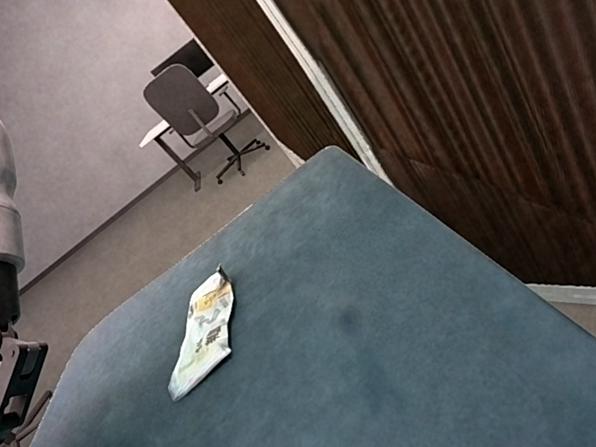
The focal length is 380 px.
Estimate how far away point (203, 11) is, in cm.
117.3
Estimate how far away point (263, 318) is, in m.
0.497
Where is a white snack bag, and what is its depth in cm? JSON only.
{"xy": [207, 327], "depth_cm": 52.8}
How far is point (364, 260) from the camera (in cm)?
46.4
